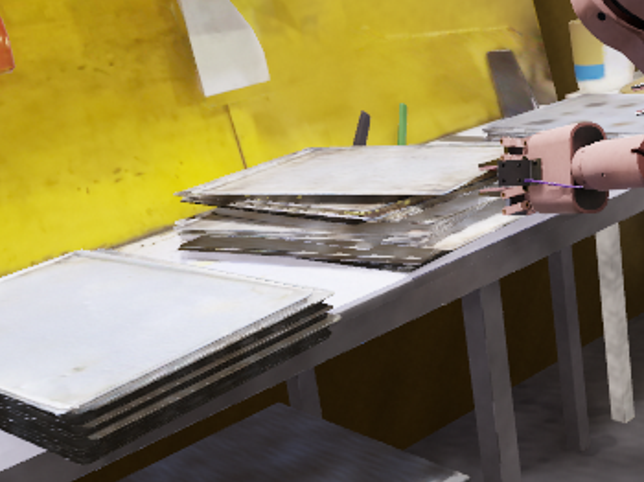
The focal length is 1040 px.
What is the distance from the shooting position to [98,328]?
3.604 feet

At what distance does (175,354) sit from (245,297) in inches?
6.07

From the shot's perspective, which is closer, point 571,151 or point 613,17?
point 613,17

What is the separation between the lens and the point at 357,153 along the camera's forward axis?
5.550ft

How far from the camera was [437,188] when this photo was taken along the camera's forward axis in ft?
4.42

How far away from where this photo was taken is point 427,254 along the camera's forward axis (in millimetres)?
1296

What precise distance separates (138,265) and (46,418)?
36.7 cm

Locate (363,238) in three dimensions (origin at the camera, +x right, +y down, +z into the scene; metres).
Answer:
(0.054, -0.004, 1.342)

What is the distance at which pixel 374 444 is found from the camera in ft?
5.00

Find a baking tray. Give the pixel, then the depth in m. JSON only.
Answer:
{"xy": [442, 160], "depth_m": 1.524}

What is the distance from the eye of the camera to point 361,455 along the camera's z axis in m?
1.50

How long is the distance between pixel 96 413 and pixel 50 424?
1.78 inches

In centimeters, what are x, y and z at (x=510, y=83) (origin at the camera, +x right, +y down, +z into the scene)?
(40.0, -33.4, 219.3)

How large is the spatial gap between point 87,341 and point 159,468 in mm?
548

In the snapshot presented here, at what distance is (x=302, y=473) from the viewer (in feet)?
4.83

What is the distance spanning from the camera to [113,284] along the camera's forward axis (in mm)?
1243
